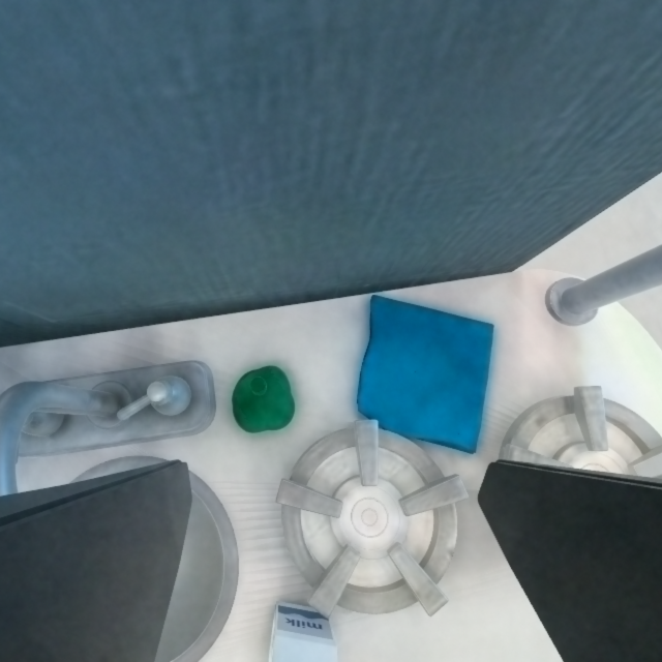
Prompt: Could you tell me the width of the blue cloth @ (x=443, y=404)? Tell me briefly.
Response: Looks like 0.099m.

Prompt: How far into the scene is the green pepper @ (x=254, y=401), counting from the camera? Tell me briefly.
Response: The camera is 0.315m from the green pepper @ (x=254, y=401).

Prompt: How wide do my fingers need to spread to hold the green pepper @ (x=254, y=401)? Tell me briefly.
Response: Looks like 0.047m.

Prompt: Estimate the camera's range to the tap handle @ (x=176, y=391). Tell me briefly.
Response: I'd estimate 0.304m.

